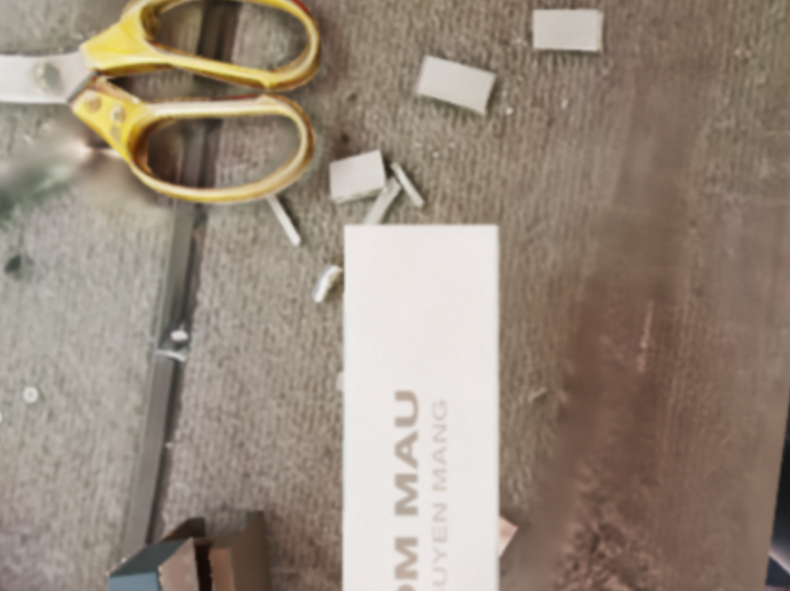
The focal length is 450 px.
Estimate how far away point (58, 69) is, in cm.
19.2
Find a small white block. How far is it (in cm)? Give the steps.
Pixel: (454, 87)
Endpoints: (418, 71), (489, 92)
Size in pixels = √((489 - 418)² + (92 - 71)²) = 74 px
Real size ≈ 3.1 cm
Distance from the camera = focal length × real size / size in pixels = 450 × 3.1 / 74 = 18.9 cm
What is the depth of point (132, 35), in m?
0.19
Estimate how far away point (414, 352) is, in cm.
9.6
